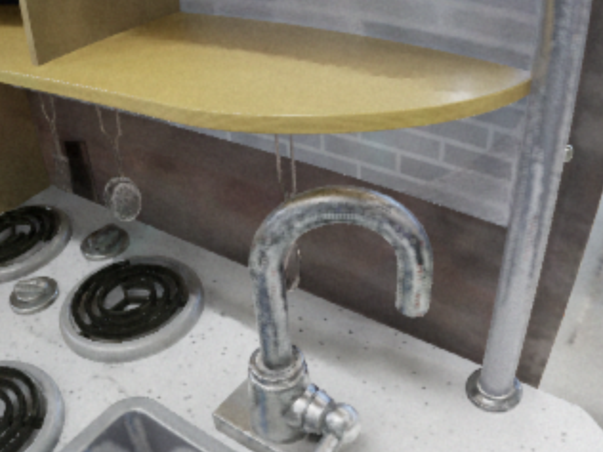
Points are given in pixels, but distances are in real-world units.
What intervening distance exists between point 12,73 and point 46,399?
242 millimetres

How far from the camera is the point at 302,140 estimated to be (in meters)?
0.425

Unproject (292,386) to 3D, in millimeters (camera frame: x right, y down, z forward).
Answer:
(-6, 96, 363)

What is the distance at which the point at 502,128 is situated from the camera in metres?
0.328

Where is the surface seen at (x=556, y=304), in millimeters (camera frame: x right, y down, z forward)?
(171, 50, 387)

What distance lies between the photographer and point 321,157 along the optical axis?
0.422 meters

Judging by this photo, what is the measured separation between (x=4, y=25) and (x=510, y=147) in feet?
1.393

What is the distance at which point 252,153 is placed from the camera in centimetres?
49.8

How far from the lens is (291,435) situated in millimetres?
379

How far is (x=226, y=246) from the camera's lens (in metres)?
0.583

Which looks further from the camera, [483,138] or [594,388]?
[594,388]

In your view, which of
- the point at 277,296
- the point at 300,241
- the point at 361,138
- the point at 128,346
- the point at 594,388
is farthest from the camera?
the point at 594,388

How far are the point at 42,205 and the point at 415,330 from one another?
454 mm

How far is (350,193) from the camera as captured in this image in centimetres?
29.9

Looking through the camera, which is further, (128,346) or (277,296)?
(128,346)

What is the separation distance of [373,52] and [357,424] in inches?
8.60

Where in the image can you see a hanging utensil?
[123, 191]

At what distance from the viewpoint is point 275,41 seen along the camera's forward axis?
34.8 cm
